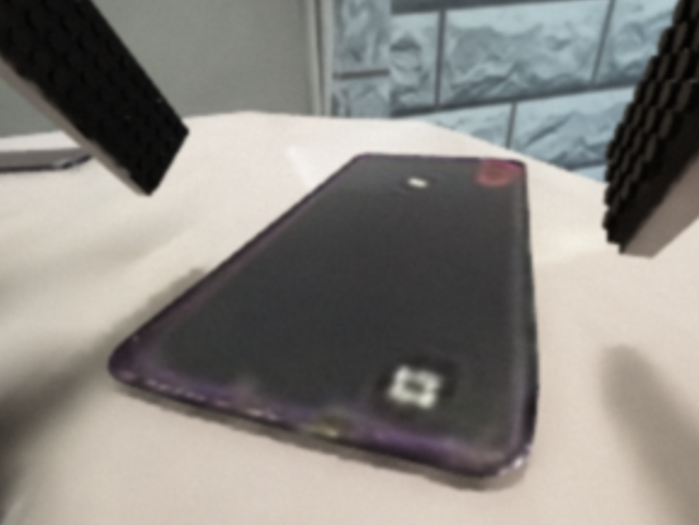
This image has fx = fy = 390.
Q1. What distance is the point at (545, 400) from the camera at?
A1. 72 mm

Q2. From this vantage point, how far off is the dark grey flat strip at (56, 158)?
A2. 223 mm

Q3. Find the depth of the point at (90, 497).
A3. 57 mm

